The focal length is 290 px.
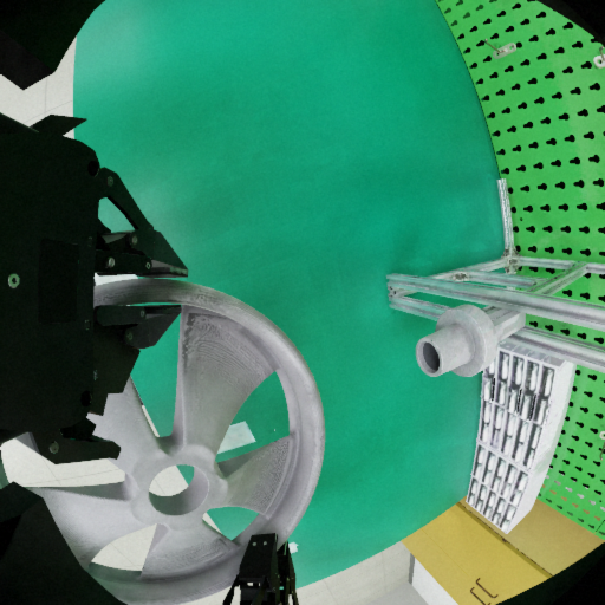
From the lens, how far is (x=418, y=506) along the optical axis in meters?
0.673

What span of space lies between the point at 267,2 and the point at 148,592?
842 millimetres

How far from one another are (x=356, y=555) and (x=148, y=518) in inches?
32.05

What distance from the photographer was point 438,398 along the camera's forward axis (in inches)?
23.76

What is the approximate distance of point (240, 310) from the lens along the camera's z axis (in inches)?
7.68

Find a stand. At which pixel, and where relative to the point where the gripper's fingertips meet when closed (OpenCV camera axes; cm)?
(464, 344), offset (22.8, 4.4, 5.3)

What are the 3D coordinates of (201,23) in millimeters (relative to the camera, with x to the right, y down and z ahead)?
(-172, -477, 318)

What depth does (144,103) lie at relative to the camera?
324 mm

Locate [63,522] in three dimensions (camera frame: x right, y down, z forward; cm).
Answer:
(-17.9, 16.4, 12.2)

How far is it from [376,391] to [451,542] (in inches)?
46.17

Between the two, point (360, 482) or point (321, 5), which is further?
point (360, 482)

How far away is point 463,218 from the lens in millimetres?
552

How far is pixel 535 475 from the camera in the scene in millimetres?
517

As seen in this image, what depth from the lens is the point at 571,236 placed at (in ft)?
1.481

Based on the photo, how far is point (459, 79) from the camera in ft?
1.667

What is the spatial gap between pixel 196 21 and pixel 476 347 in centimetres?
62.5

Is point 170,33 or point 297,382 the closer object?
point 297,382

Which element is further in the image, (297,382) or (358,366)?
(358,366)
